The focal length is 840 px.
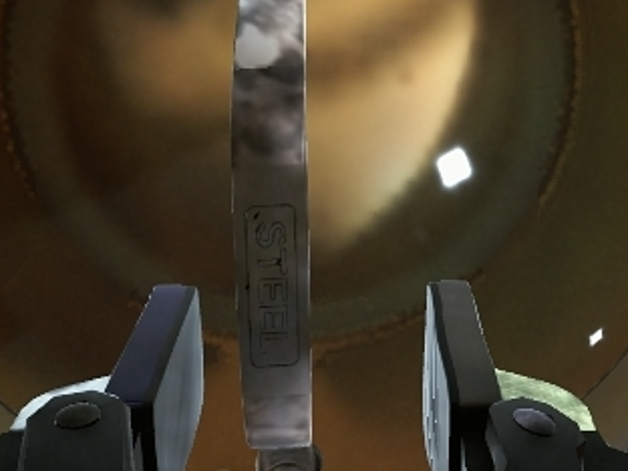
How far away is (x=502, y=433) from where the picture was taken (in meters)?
0.10

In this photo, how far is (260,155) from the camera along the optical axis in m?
0.13

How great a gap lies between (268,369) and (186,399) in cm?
2.0

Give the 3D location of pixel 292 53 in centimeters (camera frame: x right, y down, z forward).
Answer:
(-0.3, -3.0, 13.6)

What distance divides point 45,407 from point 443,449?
0.05 meters

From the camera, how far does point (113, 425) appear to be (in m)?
0.10

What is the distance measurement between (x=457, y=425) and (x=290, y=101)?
5.6 centimetres

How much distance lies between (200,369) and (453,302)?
0.04 meters

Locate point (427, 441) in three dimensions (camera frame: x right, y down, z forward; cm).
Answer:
(1.8, 3.2, 13.2)

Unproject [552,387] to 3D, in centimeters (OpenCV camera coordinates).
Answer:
(3.2, 2.1, 11.5)

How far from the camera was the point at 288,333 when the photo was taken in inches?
5.60

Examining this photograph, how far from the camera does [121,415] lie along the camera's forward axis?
99mm

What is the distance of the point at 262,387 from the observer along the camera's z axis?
0.482 feet

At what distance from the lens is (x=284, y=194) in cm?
13.4

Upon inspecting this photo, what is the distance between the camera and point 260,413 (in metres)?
0.15

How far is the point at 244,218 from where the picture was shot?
13.5 centimetres

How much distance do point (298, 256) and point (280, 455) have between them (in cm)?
7.0
